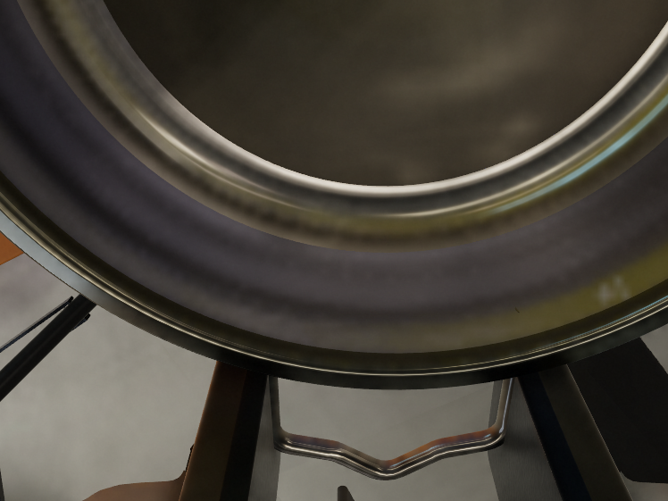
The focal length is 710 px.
Query: Work out whether the surface at (399,239) or the surface at (54,446) is the more distant one.
Result: The surface at (54,446)
Query: Farther one, the surface at (81,293) or the surface at (183,140)?
Result: The surface at (183,140)
Query: camera to the surface at (223,305) distance pls
In millimeters, please.
Result: ~81 mm
